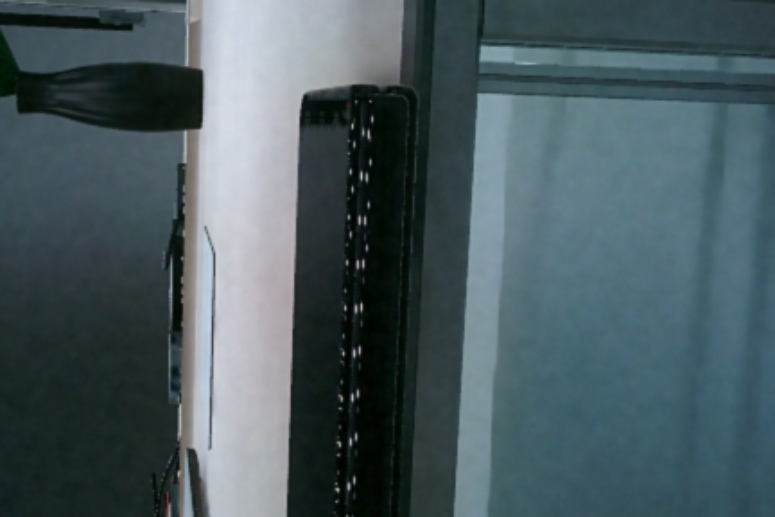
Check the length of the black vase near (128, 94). It measures roughly 19.9 cm.
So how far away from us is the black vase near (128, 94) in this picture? Its depth is about 117.7 cm.
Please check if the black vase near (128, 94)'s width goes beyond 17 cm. no
